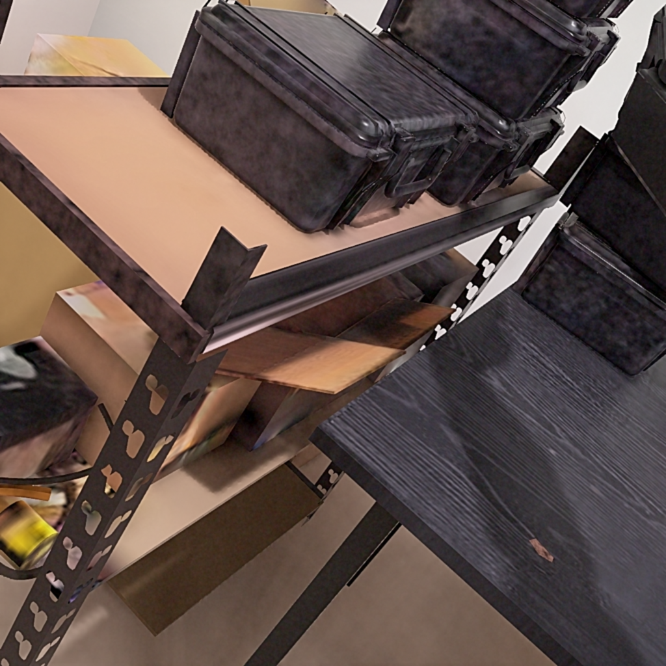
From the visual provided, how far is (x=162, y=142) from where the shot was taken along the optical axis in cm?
75.7

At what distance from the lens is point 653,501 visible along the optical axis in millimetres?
878

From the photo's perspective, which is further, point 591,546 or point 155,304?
point 591,546

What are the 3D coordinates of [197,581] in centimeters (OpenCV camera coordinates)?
(-22.6, 41.4, 137.6)

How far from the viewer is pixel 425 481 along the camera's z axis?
708mm

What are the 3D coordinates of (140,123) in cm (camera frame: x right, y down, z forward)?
(-17.7, -19.3, 76.3)

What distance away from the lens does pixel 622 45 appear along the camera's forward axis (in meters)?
1.653

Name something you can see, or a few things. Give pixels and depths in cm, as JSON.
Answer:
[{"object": "black case", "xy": [229, 88], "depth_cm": 74.6}, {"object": "black metal shelf rack", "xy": [185, 376], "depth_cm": 59.0}]

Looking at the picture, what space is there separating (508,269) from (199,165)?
4.095ft

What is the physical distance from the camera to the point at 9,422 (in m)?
0.797

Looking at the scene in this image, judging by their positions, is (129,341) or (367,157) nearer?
(367,157)

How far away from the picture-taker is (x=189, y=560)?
140.0cm

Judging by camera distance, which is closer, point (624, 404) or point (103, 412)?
point (103, 412)

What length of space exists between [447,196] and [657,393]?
1.313 ft

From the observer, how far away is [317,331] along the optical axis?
3.301 feet

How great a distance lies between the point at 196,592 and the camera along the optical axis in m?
1.359

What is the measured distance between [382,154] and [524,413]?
0.338 m

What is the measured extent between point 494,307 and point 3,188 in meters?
0.919
